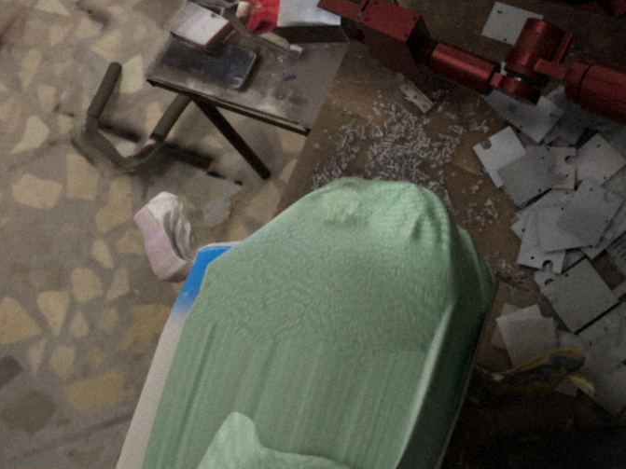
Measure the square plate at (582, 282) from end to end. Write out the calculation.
Real size ~ 7.5 cm
Edge pixels: (556, 312), (602, 279)
Apparent size = sqrt((602 - 556)**2 + (312 - 279)**2) = 57 px
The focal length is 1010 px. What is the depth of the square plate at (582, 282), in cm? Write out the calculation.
Depth = focal length * real size / apparent size = 1010 * 7.5 / 57 = 132.9 cm
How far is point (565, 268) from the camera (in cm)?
134.7
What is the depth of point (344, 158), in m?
1.483
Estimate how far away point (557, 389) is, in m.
1.298
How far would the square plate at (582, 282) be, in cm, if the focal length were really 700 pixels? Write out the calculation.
Depth = focal length * real size / apparent size = 700 * 7.5 / 57 = 92.1 cm
